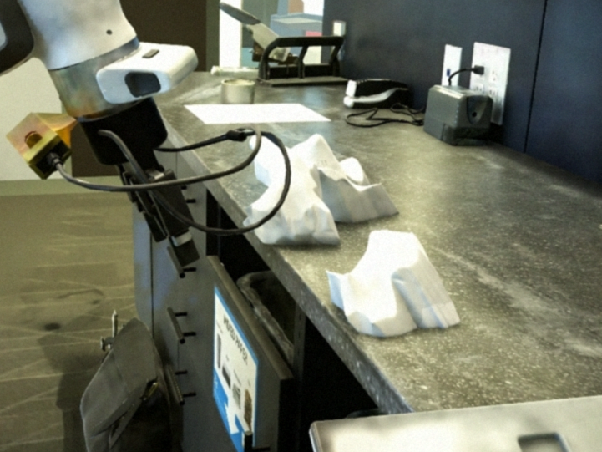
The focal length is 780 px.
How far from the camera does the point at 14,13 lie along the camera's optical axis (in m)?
0.666

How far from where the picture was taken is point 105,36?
686 millimetres

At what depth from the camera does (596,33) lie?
1296 millimetres

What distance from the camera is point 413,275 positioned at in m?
0.738

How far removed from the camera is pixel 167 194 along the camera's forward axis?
0.719 meters

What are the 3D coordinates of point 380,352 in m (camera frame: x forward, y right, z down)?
(0.695, 0.071, 0.113)

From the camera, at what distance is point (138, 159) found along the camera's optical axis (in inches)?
28.87

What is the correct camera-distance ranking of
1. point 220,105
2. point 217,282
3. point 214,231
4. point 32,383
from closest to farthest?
point 214,231 → point 217,282 → point 220,105 → point 32,383

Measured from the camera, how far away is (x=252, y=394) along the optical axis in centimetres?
113.3

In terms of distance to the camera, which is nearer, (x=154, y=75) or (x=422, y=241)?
(x=154, y=75)

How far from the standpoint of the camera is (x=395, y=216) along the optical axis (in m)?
1.081

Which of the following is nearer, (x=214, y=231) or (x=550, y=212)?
(x=214, y=231)

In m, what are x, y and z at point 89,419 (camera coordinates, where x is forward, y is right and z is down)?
(1.987, -0.542, 0.497)

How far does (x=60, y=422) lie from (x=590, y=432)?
1845mm

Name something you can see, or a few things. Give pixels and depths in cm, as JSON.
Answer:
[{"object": "white crumpled paper", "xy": [370, 299], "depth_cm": 73.2}, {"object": "cabinet door", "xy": [254, 383], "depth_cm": 112.0}, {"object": "shoulder bag", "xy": [126, 403], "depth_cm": 178.4}, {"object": "white flat paper sheet", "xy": [283, 111], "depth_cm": 181.3}]

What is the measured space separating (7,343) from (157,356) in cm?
81.2

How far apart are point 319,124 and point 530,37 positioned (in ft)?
1.546

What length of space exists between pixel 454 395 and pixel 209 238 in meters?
0.835
